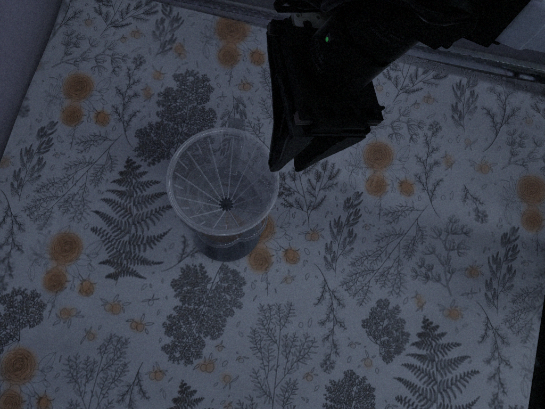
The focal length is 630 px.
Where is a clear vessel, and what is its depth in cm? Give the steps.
Location: (243, 155)
Endpoints: (200, 132), (248, 240)
Size in the image = √((248 − 200)² + (240 − 132)²) = 118 px
Actual size ≈ 12.4 cm
Distance from the camera = focal length × actual size ÷ size in the image = 630 × 12.4 ÷ 118 = 66.2 cm
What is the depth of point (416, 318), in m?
0.774
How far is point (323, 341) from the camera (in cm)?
76.3
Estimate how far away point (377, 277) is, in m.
0.786
